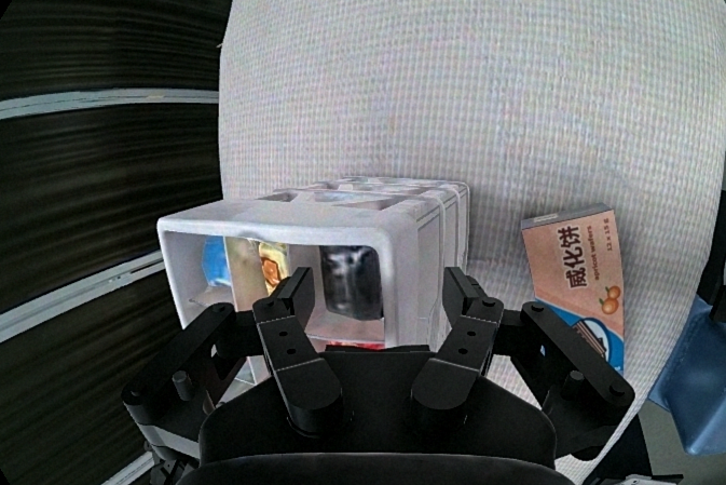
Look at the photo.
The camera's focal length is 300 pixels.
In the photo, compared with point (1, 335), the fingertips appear higher.
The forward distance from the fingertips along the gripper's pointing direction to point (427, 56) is 19.7 cm.
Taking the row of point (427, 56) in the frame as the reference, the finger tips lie below it.
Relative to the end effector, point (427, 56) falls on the right.
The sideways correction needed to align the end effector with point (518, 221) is 14.8 cm to the right.
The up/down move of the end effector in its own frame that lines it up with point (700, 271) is 2.8 cm down.
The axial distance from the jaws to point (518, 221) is 15.4 cm.
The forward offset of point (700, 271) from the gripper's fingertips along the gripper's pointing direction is 5.2 cm.
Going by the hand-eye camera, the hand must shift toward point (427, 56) up.
